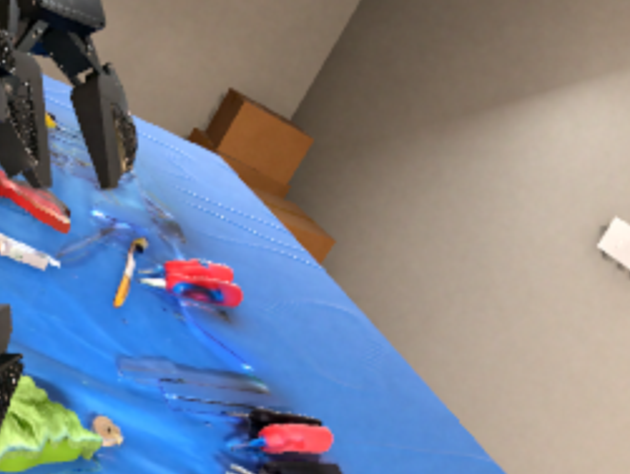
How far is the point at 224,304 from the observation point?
0.719 m

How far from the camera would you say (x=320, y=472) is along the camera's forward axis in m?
0.509

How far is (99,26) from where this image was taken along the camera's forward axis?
15.08 inches

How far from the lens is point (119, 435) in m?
0.408

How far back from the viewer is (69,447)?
0.352 meters

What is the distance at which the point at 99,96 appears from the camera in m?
0.389
